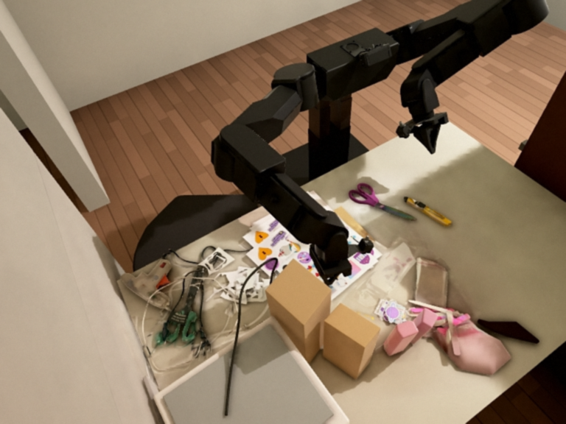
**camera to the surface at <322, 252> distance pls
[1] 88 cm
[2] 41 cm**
[1]

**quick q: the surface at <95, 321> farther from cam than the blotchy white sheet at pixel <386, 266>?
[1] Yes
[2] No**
[2]

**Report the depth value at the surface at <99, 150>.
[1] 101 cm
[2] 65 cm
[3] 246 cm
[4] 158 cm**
[3]

